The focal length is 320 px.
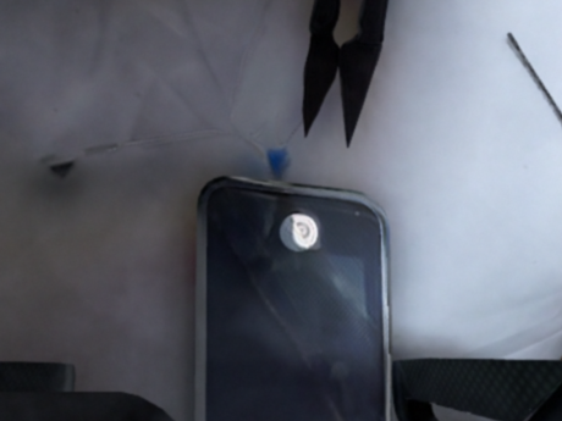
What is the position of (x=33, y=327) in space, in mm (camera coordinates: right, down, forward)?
(-90, 42, 109)

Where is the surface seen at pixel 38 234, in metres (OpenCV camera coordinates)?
(-0.094, 0.009, 0.114)

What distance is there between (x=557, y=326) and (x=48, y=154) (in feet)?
0.752

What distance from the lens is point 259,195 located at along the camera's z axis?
119 mm

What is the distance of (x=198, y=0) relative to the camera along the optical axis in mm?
125

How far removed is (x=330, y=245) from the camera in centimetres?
12.1

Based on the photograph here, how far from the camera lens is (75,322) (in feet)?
0.374

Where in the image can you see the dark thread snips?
(326, 53)

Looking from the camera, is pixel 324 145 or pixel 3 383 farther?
pixel 324 145

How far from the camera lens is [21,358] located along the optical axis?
10.5 cm

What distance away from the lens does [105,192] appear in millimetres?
124

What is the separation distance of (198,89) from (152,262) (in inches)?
2.93

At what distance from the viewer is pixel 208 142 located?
5.09 inches

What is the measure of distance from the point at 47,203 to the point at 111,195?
0.024 meters

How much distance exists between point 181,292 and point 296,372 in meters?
0.053

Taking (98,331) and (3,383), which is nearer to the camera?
(3,383)

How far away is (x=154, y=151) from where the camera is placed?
12.8cm

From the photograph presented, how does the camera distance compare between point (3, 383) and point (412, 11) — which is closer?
point (3, 383)
